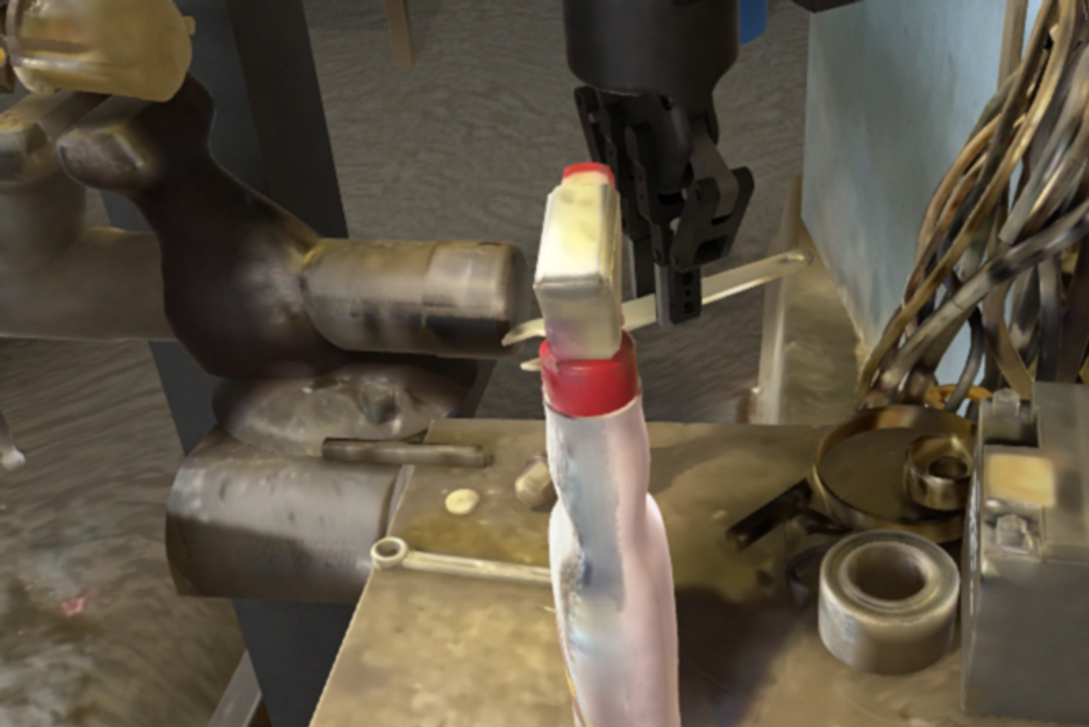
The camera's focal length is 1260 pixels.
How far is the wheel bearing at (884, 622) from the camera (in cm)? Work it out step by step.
True size ≈ 7.1 cm
Opposite edges: (880, 674), (894, 530)
Size in the image = √((894 - 880)² + (674 - 530)²) = 145 px
Distance = focal length · true size / size in the image = 1260 · 7.1 / 145 = 61.7 cm
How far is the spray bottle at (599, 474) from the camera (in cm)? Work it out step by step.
True size ≈ 3.5 cm
Opposite edges: (552, 480), (649, 469)
Size in the image = √((649 - 552)² + (480 - 469)²) = 98 px
Distance = focal length · true size / size in the image = 1260 · 3.5 / 98 = 45.0 cm
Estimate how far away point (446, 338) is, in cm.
74.9
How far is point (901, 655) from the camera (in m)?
0.58
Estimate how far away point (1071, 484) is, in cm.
51.9
